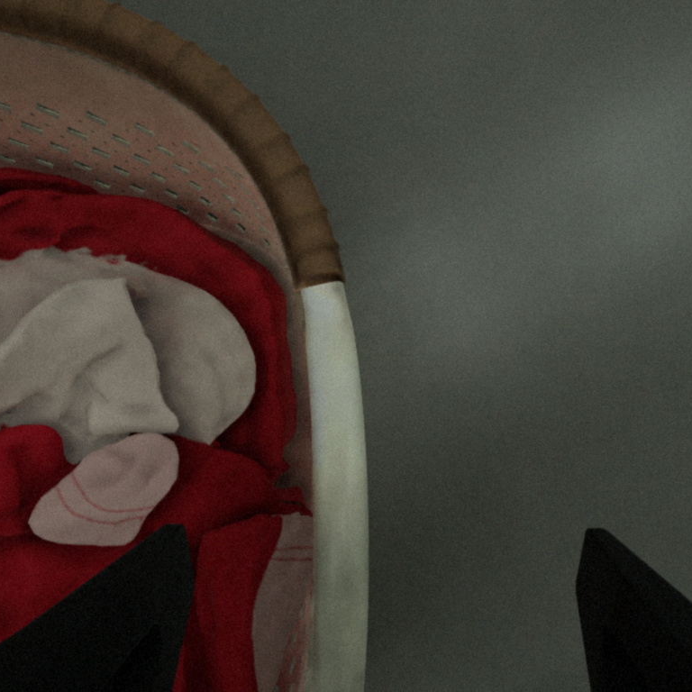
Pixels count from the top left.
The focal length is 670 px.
<question>Horizontal alignment with the point at (270, 309) requires moving which way, left or right?</question>
<answer>left</answer>
<question>What's the distance from my viewpoint to the point at (270, 309)?</question>
<answer>0.254 m</answer>
<question>I need to point straight at the point at (518, 669). How much left/right, how much up/down?</question>
<answer>0.049 m to the right, then 0.180 m down</answer>
